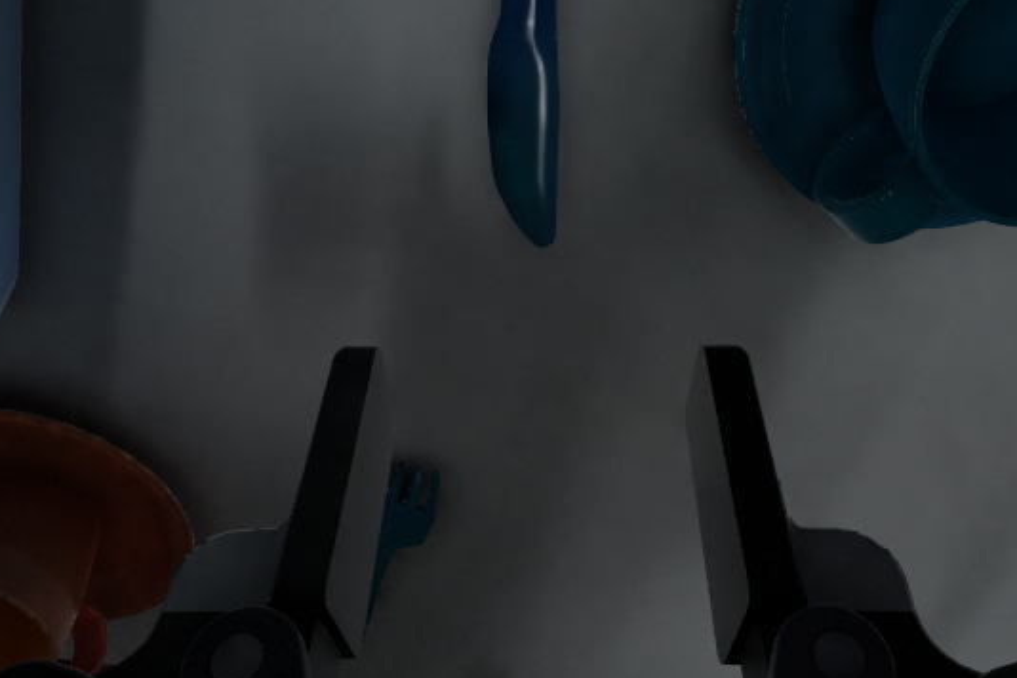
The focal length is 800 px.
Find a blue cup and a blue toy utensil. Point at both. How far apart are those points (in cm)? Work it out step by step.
Blue cup: at (993, 12), depth ≈ 16.7 cm
Blue toy utensil: at (522, 42), depth ≈ 17.4 cm
Gap across the image ≈ 9.9 cm
Depth gap = 17.4 − 16.7 = 0.7 cm
Straight-line distance = √(gap across the image² + depth gap²) = √(9.9² + 0.7²) = 9.9 cm
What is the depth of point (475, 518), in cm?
26.3
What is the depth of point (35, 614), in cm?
21.4
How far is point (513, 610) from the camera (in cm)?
29.0
